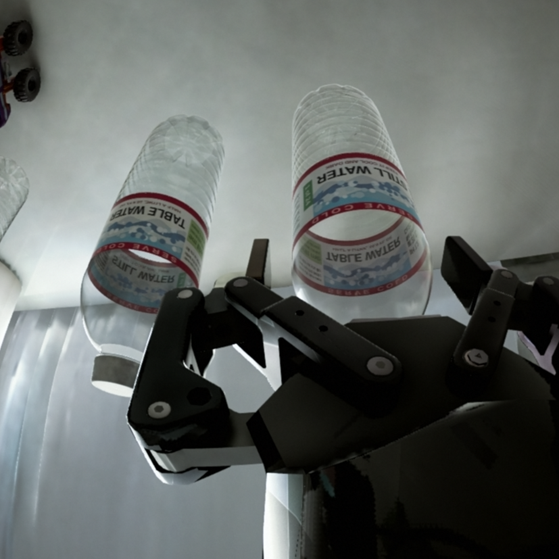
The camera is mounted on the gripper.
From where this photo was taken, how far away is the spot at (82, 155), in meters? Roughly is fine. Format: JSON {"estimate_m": 0.26}
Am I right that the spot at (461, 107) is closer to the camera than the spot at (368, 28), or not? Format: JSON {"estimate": false}
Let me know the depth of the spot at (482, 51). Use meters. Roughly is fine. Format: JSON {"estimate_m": 0.18}
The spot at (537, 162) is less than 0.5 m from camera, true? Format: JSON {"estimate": true}
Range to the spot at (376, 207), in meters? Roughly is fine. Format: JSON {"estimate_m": 0.13}
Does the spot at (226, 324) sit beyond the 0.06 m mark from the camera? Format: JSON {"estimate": true}
